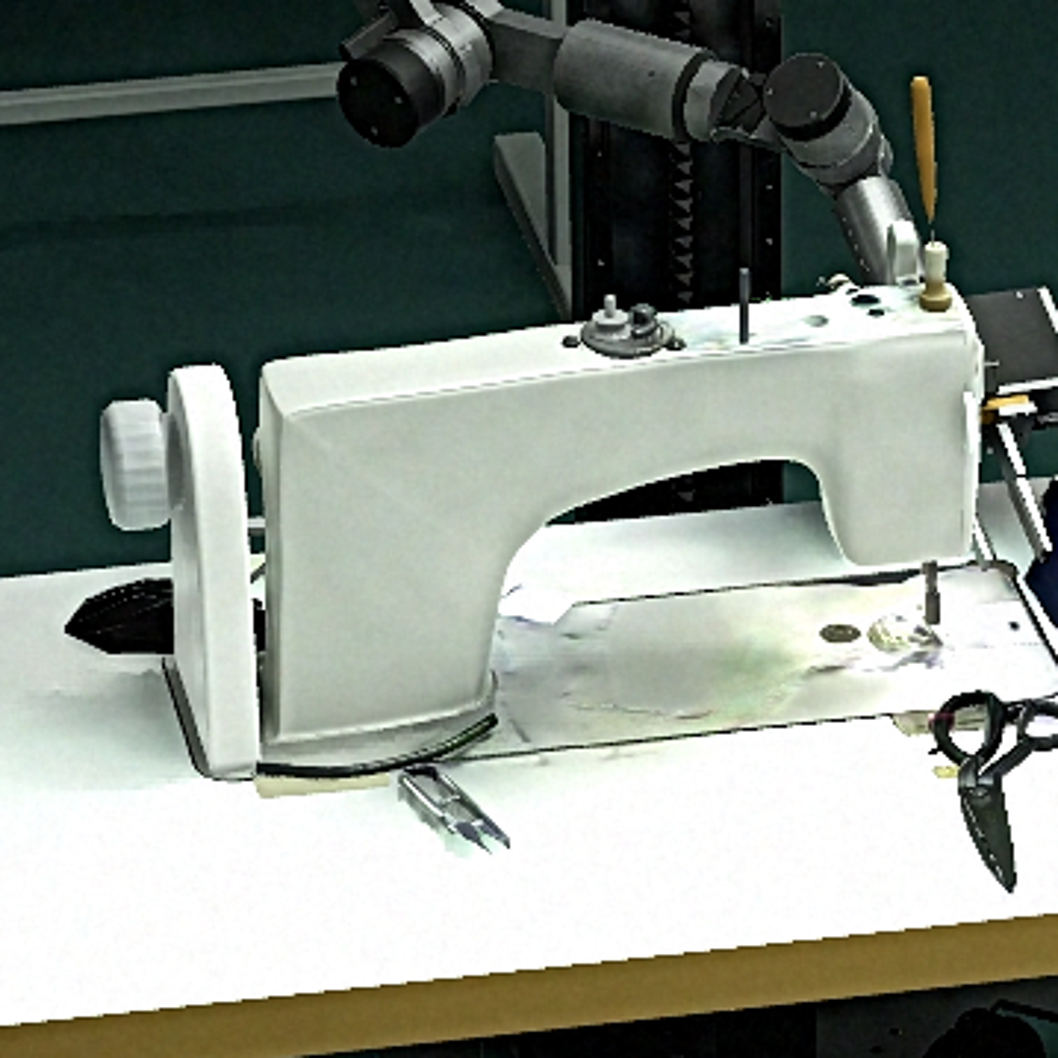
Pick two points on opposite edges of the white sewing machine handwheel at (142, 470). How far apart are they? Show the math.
Real size ≈ 7.3 cm
Endpoints: (135, 401), (148, 527)
Size in the image = √((148 − 135)² + (527 − 401)²) = 127 px
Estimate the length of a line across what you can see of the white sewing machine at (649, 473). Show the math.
Real size ≈ 42.7 cm
Endpoints: (265, 560), (980, 400)
Size in the image = √((980 − 265)² + (560 − 400)²) = 733 px
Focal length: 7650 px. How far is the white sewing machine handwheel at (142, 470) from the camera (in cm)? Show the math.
Depth = focal length × real size ÷ size in the image = 7650 × 7.3 ÷ 127 = 439.7 cm
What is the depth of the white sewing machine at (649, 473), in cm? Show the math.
Depth = focal length × real size ÷ size in the image = 7650 × 42.7 ÷ 733 = 445.6 cm
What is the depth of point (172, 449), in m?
4.390
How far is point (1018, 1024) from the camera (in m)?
5.342
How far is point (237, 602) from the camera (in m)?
4.385
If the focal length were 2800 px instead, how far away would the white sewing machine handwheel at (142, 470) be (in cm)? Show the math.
Depth = focal length × real size ÷ size in the image = 2800 × 7.3 ÷ 127 = 160.9 cm
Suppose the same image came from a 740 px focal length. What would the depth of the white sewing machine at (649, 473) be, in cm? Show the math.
Depth = focal length × real size ÷ size in the image = 740 × 42.7 ÷ 733 = 43.1 cm
